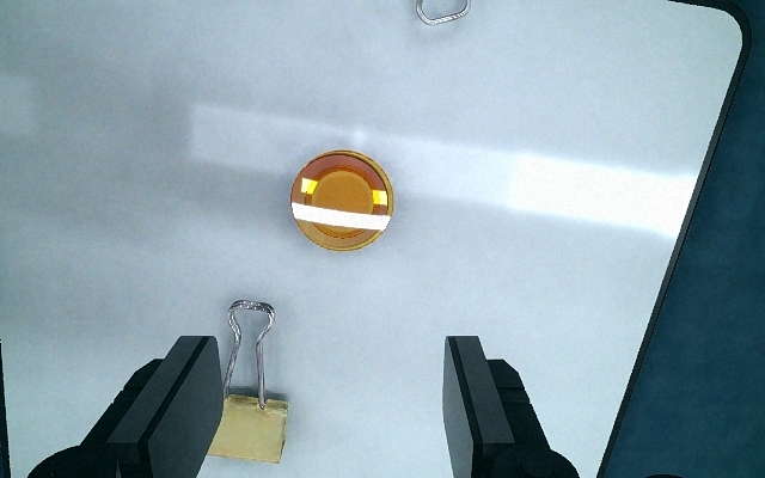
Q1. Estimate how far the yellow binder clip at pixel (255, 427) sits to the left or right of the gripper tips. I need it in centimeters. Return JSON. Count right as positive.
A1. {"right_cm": -3.3}

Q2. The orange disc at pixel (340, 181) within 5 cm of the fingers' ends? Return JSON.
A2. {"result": false}

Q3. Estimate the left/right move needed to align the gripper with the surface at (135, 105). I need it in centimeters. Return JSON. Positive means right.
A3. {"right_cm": -6.3}

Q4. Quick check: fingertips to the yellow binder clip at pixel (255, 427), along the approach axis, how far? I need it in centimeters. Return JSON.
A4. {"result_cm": 5.7}

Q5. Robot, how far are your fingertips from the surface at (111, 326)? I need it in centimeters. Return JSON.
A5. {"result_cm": 10.8}

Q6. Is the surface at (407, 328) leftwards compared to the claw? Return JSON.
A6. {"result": false}

